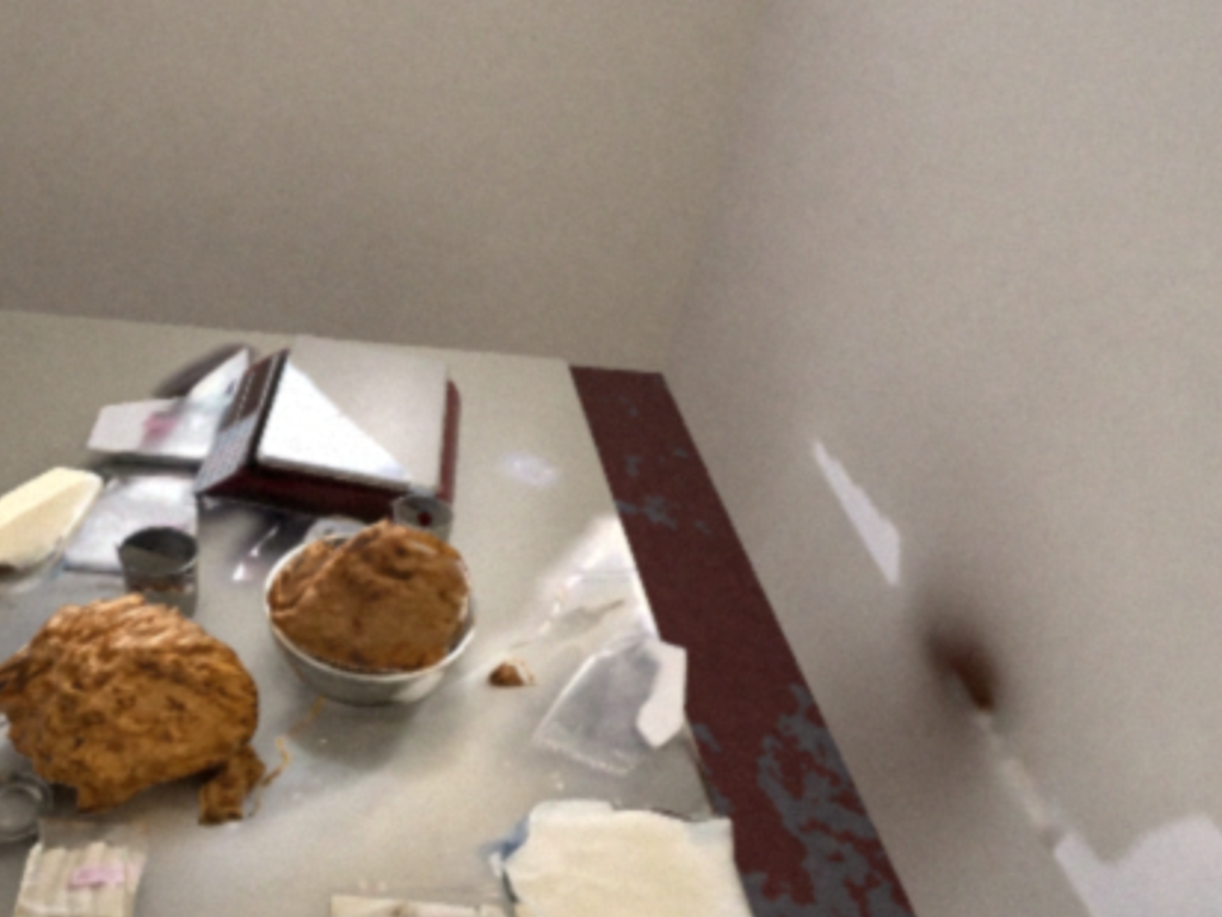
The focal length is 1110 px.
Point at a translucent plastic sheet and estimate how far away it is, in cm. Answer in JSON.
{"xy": [608, 705], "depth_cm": 131.2}
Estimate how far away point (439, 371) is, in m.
1.649
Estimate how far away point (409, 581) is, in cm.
121.7
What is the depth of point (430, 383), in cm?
161.8
